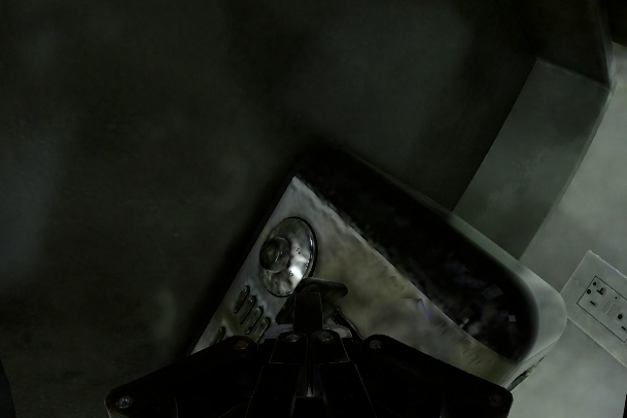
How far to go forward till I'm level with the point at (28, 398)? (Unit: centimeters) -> Approximately 2.5 centimeters.
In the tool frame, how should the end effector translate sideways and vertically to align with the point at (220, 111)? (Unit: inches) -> Go 2.0 inches left and 3.8 inches up.
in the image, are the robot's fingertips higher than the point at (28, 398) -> Yes.
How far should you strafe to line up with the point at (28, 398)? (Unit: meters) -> It comes to 0.235 meters left.
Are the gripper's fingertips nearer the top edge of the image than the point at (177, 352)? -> Yes.
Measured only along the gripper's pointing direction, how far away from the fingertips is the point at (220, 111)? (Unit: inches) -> Something like 2.1 inches.
